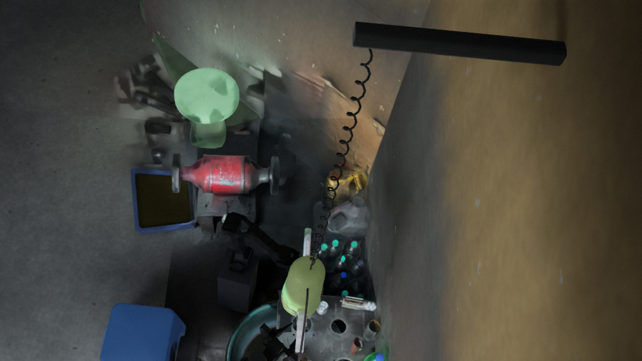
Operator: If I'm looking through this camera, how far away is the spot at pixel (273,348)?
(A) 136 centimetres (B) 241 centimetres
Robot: (B) 241 centimetres
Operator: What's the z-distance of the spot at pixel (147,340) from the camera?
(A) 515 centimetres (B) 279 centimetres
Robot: (B) 279 centimetres
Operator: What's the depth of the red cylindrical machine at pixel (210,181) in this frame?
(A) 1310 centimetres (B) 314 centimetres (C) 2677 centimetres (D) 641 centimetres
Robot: (B) 314 centimetres
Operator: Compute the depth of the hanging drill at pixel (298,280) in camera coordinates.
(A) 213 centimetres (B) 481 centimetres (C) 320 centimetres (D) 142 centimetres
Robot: (A) 213 centimetres
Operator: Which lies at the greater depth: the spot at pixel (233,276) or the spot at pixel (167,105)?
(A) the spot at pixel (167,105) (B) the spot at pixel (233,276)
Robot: (A) the spot at pixel (167,105)
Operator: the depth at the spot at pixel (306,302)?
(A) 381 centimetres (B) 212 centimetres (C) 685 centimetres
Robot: (B) 212 centimetres
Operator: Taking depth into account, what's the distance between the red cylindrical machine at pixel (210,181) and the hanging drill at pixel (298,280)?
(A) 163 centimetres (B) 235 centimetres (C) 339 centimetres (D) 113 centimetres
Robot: (D) 113 centimetres
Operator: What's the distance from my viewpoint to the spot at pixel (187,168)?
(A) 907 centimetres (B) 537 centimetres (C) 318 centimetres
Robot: (C) 318 centimetres
